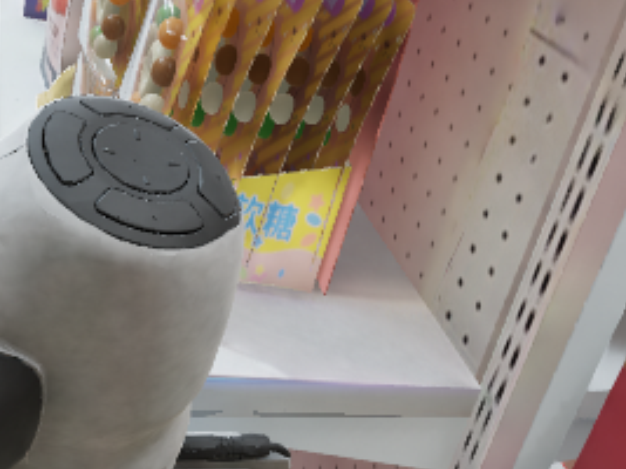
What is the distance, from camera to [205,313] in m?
0.296

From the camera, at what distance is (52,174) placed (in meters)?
0.267

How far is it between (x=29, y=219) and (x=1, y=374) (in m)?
0.048

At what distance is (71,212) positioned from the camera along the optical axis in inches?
10.37

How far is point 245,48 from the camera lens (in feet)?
1.626

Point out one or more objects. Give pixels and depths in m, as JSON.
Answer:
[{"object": "yellow carded package", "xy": [165, 17], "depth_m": 0.494}]

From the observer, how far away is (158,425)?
1.068 feet

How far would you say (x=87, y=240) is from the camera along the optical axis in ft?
0.859

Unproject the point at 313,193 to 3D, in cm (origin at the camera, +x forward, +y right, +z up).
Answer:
(54.8, 0.0, 2.5)

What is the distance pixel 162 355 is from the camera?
0.295m

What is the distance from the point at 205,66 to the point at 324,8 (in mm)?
88

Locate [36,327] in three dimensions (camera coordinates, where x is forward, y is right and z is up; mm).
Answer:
(276, -81, -27)

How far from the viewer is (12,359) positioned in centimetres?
27.8
